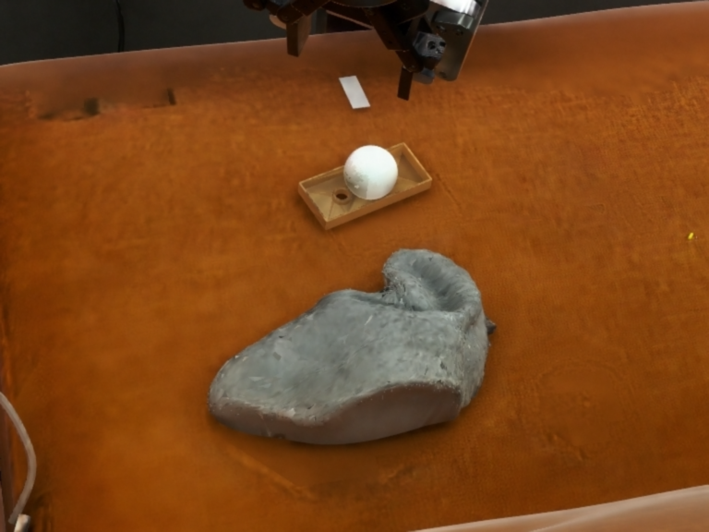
| relative depth point (692, 43) wrt the white cable at pixel (27, 489) | 282 millimetres. |
| range to point (531, 124) | 950 millimetres. |
| 3D distance between point (132, 65) and the white cable at pixel (27, 489) | 383 millimetres. |
